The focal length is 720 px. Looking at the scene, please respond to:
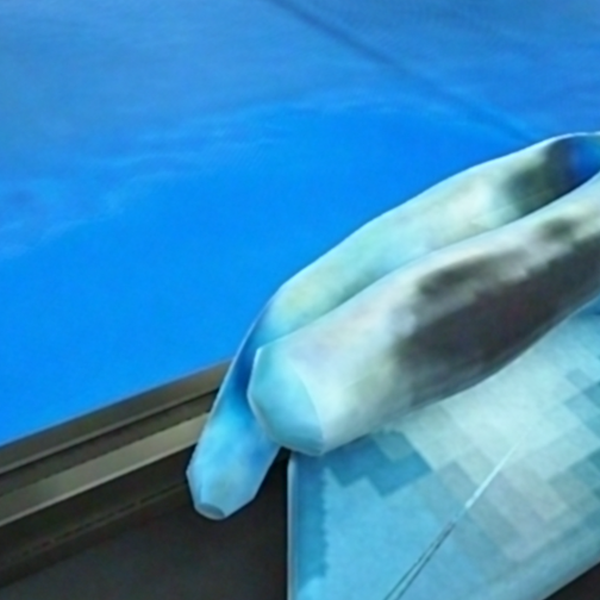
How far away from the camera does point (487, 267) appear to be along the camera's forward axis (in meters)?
0.116

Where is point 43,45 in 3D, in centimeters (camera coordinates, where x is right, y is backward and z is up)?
(-12.6, -35.7, 12.5)

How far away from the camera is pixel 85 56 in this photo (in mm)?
350

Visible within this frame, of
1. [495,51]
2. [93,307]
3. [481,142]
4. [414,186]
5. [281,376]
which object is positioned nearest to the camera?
[281,376]

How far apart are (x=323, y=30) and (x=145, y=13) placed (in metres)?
0.099

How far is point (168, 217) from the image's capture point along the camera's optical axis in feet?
0.819

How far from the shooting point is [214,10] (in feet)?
1.341

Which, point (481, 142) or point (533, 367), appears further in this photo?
point (481, 142)

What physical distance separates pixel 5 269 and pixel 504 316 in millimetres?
166

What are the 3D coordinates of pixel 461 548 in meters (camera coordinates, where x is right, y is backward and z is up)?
(0.030, -0.136, -0.047)

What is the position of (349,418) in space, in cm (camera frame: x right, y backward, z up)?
(0.7, -10.3, -1.7)

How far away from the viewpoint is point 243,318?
0.212 m

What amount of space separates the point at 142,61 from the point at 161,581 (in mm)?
267

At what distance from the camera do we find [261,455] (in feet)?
0.421

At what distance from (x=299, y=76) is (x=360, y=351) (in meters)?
0.266

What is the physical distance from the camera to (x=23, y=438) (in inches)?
5.99

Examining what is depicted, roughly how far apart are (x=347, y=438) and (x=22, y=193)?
193 millimetres

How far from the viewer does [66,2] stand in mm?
405

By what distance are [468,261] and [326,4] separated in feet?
1.161

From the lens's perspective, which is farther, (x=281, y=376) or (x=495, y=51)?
(x=495, y=51)

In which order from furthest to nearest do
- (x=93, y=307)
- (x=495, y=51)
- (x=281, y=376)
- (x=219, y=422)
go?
(x=495, y=51) > (x=93, y=307) > (x=219, y=422) > (x=281, y=376)

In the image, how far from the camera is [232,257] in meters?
0.234

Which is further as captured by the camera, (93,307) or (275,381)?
(93,307)
